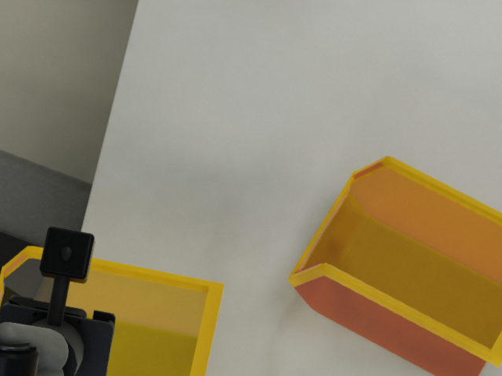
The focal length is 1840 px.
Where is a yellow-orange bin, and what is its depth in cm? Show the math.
Pixel: (393, 257)
Edges: (380, 346), (462, 193)
Span in the image = √((462 - 380)² + (346 - 193)²) = 174 px
Real span ≈ 18.3 cm
Depth = focal length · real span / span in the image = 1840 · 18.3 / 174 = 193.5 cm
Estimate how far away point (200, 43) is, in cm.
208.7
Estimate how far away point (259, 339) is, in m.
1.94
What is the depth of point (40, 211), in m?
2.63
